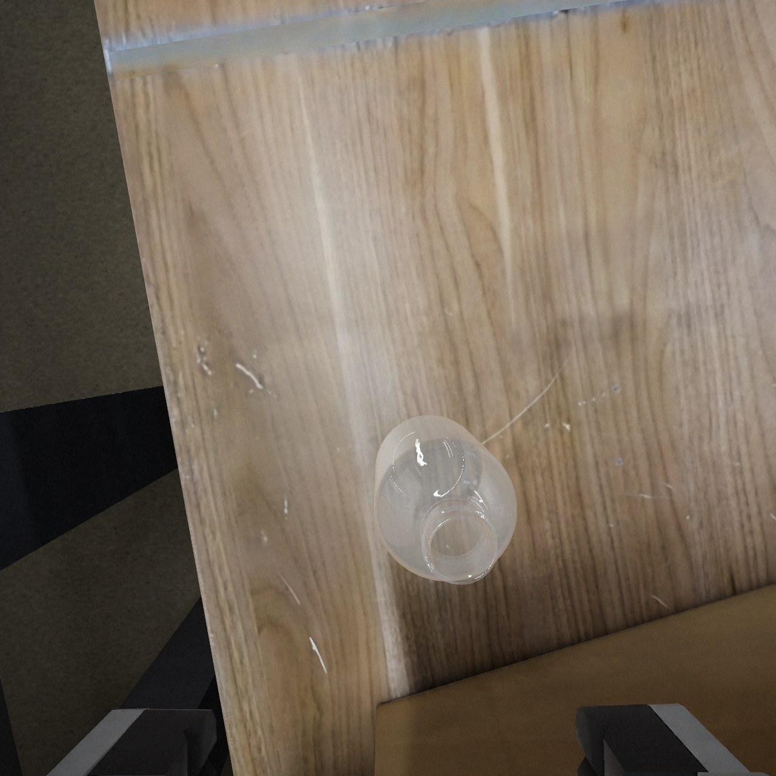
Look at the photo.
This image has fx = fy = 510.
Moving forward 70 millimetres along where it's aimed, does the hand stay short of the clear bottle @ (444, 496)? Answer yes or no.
yes
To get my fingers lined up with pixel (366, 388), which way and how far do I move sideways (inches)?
0.7 inches to the left.
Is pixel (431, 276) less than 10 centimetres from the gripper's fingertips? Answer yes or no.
no
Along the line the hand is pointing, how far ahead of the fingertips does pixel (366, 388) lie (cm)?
That'd be 22.8 centimetres.
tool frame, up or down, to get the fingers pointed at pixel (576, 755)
It's down.
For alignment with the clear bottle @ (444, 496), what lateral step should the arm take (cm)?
It comes to 1.8 centimetres to the right.
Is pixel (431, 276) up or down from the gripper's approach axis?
It's up.
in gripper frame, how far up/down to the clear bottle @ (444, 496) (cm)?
Go 2.1 centimetres up.
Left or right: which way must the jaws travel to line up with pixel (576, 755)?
Right, no doubt.
